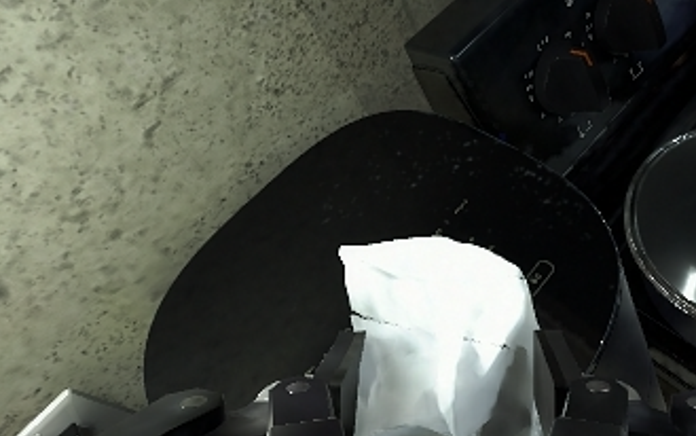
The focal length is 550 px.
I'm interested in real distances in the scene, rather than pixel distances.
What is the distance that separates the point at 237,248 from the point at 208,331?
55mm

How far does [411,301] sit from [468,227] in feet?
0.51

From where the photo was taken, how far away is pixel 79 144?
0.36m

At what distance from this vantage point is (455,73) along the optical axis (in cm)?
34.7

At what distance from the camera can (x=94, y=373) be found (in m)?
0.45

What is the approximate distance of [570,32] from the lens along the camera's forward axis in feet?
1.21

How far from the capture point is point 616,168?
50.7cm

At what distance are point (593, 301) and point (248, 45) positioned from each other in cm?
27.5

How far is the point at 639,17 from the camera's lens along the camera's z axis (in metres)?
0.35

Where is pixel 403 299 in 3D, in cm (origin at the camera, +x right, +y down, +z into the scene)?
(1.9, 2.4, 17.5)

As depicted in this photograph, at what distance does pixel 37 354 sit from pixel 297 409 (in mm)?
363

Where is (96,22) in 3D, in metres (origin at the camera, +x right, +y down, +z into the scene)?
(-0.137, -0.113, 0.332)

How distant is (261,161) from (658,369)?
39.1 centimetres

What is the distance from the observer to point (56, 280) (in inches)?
15.75

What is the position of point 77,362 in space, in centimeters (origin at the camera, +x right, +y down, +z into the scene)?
(-17.7, 9.5, 44.0)

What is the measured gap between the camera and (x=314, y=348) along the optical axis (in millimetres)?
324

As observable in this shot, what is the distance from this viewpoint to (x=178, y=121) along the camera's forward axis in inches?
15.23
